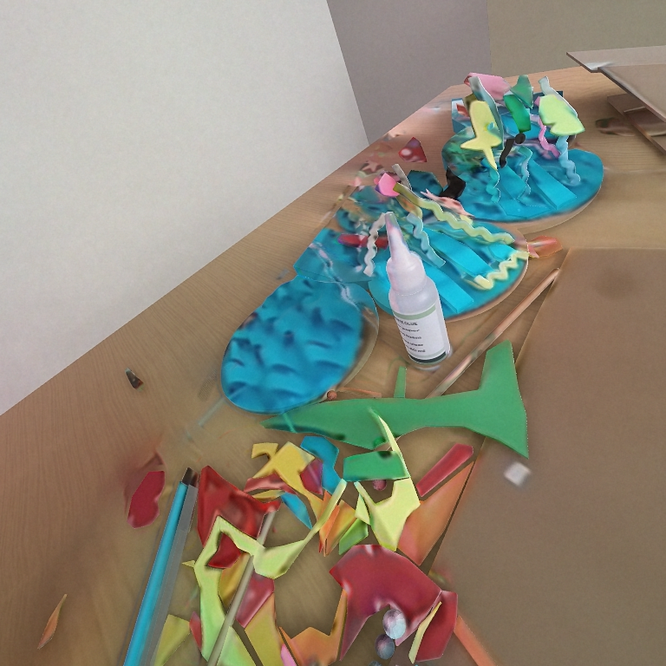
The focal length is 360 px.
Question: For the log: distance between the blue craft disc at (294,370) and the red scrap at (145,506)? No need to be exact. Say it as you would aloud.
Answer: sixteen centimetres

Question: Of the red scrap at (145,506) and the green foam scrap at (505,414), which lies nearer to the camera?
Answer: the green foam scrap

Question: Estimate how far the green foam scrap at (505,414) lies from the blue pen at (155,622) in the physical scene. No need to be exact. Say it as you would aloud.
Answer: twenty-four centimetres

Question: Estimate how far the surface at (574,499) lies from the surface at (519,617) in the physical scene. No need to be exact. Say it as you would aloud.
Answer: six centimetres

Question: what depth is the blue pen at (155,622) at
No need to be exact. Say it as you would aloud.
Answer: twenty-one centimetres

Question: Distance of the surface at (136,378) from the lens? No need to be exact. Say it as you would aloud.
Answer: forty centimetres

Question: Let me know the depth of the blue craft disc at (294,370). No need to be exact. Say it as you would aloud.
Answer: thirty-one centimetres

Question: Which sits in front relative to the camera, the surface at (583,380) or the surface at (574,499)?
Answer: the surface at (574,499)

